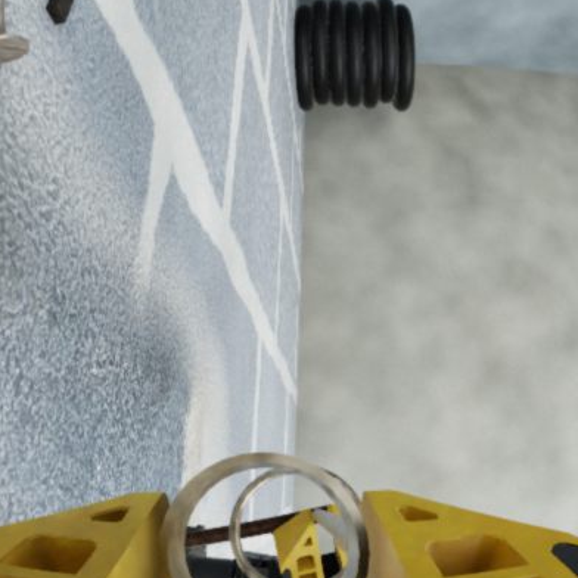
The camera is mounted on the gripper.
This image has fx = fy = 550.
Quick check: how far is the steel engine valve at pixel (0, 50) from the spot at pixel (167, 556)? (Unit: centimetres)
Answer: About 30.0 cm
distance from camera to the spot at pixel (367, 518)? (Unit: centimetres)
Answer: About 8.4 cm
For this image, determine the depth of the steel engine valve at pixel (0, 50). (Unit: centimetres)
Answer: About 26.8 cm
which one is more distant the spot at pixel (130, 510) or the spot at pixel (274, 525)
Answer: The spot at pixel (274, 525)
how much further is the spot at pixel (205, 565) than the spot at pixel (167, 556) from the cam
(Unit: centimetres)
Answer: About 54.5 cm
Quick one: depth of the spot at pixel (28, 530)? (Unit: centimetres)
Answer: About 6.8 cm
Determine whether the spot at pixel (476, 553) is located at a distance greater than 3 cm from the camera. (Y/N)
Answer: Y
